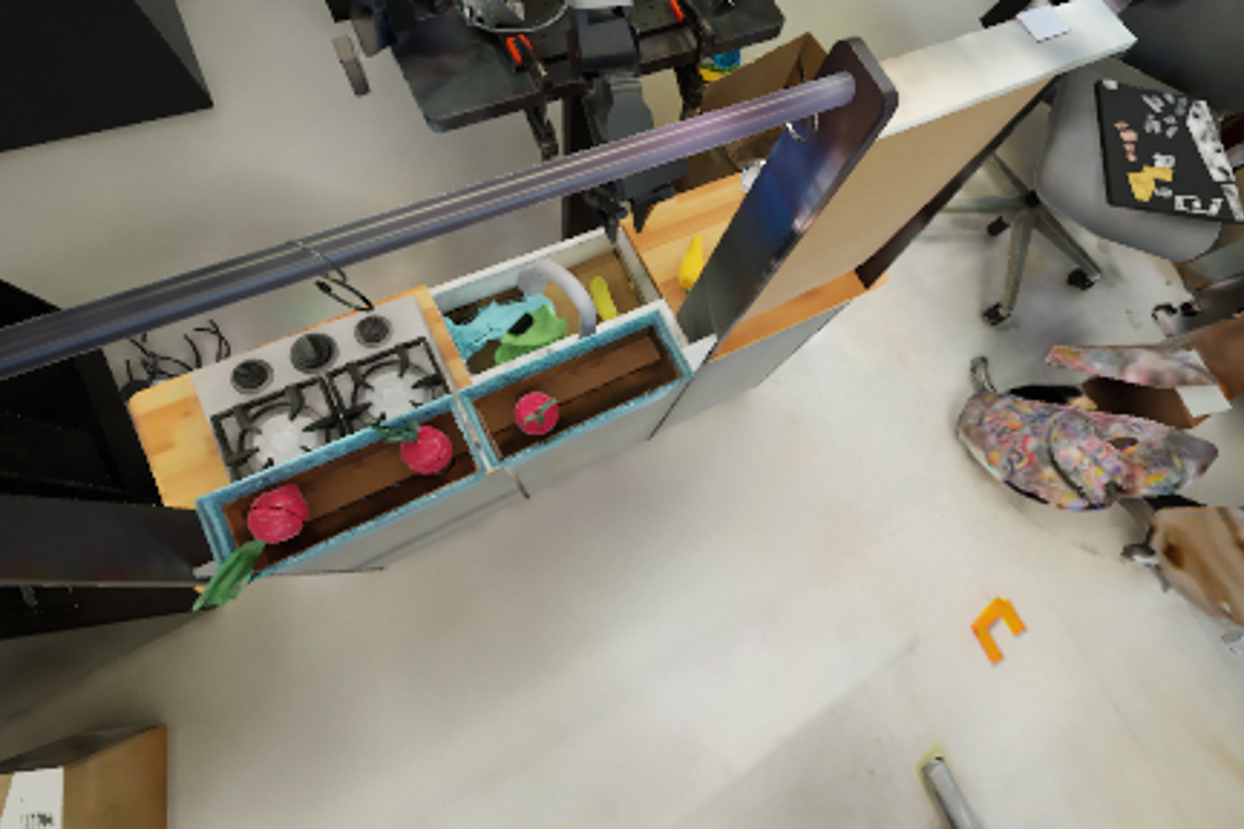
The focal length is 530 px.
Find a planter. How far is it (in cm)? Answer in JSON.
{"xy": [603, 381], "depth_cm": 68.0}
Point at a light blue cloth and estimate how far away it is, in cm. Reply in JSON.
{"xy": [473, 329], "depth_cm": 81.9}
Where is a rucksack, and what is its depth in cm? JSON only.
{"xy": [1087, 470], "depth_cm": 139.0}
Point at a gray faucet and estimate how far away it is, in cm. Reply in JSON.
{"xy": [531, 283], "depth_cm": 65.8}
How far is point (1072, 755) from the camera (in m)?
1.37
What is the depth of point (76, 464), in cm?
100.4
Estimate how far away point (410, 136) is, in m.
1.49
